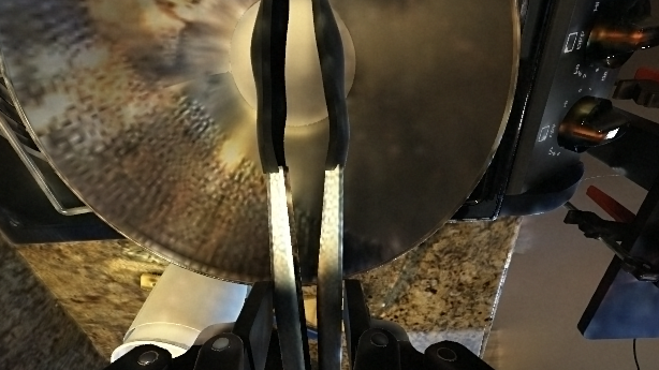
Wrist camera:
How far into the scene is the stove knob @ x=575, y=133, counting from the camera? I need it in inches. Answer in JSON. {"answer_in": 10.7}
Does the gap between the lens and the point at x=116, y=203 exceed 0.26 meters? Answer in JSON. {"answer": false}
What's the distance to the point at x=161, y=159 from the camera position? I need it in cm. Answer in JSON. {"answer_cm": 18.9}
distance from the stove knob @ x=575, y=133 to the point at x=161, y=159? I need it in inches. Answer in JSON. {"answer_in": 13.1}
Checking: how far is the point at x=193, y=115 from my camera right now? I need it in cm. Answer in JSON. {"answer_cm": 21.4}
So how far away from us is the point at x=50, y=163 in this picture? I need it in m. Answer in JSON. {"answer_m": 0.131}
